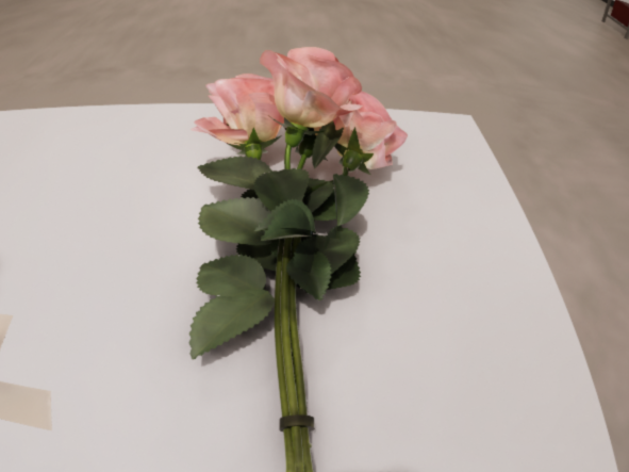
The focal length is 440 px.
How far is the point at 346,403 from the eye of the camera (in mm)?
230

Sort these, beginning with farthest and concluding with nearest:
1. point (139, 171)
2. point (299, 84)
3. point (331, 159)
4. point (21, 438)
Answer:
point (331, 159) → point (139, 171) → point (299, 84) → point (21, 438)

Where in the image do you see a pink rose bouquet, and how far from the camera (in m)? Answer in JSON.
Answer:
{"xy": [287, 98], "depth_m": 0.287}

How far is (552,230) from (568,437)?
139.7cm

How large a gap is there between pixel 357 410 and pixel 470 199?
0.679ft

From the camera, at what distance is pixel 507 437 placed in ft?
0.714

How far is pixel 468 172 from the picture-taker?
37.8cm

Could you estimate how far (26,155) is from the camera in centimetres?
35.1

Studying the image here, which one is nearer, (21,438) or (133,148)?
(21,438)

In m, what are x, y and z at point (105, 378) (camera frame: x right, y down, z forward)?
(-0.117, 0.084, 0.222)

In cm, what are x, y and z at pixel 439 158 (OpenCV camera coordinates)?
(11.6, -7.0, 38.9)

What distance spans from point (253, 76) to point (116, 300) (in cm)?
21.0

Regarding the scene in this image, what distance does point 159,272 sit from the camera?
0.278m

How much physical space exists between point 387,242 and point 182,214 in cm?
15.3

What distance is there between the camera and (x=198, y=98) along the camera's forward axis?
182.5 centimetres

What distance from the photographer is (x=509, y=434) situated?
0.719ft

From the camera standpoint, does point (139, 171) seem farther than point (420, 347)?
Yes

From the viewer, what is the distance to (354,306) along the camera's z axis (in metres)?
0.274
